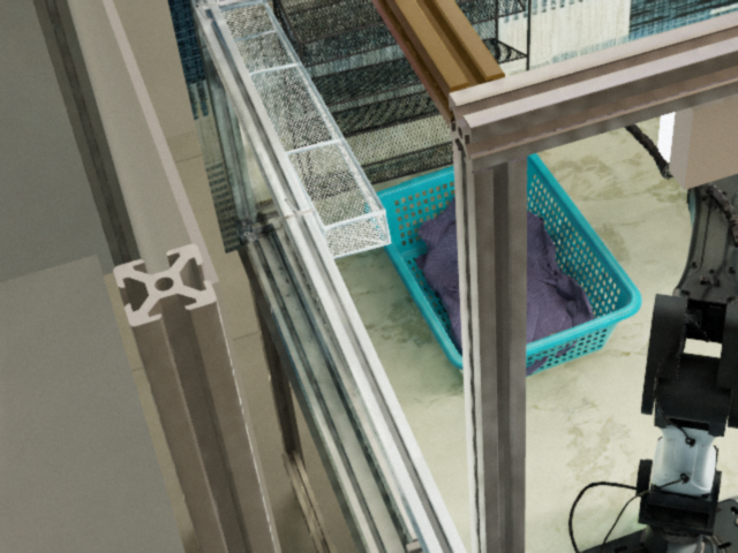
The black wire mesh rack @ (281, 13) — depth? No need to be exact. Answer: 1.8 m
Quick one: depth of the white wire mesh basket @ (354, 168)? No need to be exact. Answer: 1.6 m
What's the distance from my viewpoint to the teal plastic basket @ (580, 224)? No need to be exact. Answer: 1.8 m
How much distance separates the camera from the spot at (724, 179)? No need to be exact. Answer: 1.3 m
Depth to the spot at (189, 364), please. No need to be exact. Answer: 0.7 m
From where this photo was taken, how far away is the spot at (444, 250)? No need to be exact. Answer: 1.9 m
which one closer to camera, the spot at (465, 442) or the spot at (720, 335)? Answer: the spot at (720, 335)
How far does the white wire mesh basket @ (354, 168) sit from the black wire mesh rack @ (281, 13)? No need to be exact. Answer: 0.3 m
